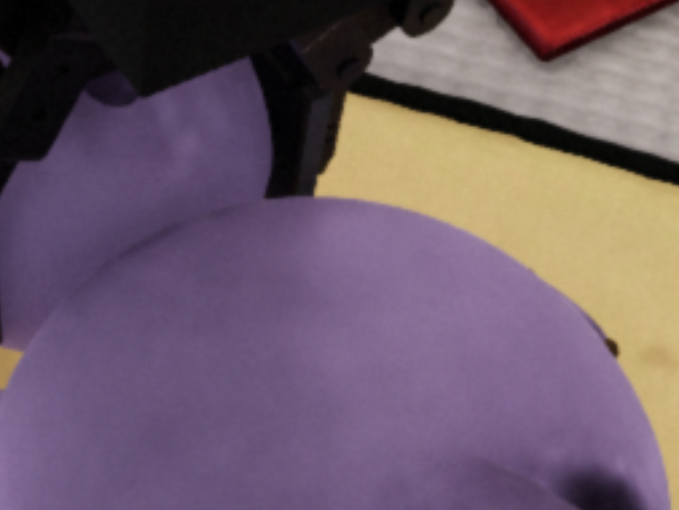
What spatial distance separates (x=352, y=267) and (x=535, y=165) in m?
0.159

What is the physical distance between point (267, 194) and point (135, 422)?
94mm

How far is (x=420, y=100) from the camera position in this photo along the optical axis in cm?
42.1

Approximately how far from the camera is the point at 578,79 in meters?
0.442

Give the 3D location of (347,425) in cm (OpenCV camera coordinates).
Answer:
(0.1, 2.7, 24.5)

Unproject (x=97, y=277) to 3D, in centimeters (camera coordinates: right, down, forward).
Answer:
(-4.3, 0.4, 28.1)

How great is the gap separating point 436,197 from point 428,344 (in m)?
0.154

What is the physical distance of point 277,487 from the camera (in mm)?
240

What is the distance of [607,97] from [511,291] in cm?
17.7

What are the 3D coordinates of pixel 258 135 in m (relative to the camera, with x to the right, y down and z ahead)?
(-0.016, -0.023, 0.312)

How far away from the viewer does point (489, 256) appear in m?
0.284

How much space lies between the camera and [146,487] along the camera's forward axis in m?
0.243

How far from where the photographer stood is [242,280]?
0.264 m

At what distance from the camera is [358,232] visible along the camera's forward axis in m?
0.277

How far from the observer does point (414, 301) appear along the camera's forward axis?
263 millimetres

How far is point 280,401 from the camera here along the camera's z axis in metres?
0.246

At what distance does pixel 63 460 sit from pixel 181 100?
75mm
